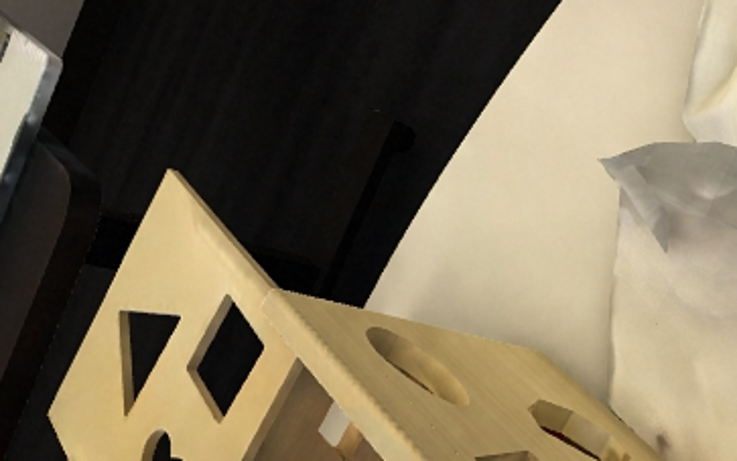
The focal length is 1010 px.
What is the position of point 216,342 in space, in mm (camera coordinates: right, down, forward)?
(-294, 217, 1999)

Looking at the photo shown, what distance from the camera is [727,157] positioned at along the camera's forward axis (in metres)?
0.285

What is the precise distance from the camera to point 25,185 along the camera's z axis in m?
0.495

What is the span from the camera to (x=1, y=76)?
528 mm

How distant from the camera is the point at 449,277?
48.1 cm

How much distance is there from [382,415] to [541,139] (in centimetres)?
21.0

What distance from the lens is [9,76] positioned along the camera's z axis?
1.704 feet

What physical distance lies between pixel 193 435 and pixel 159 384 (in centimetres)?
3.5

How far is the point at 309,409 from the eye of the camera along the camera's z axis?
1.185 feet

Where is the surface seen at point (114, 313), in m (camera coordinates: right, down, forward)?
(-0.107, 0.035, 0.439)

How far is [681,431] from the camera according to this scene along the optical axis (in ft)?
1.180

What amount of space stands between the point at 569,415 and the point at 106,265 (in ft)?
3.855

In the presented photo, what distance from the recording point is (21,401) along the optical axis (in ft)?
1.553

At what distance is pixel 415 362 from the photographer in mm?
353

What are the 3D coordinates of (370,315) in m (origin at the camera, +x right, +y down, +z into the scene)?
(0.001, 0.030, 0.360)

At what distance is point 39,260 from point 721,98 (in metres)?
0.298
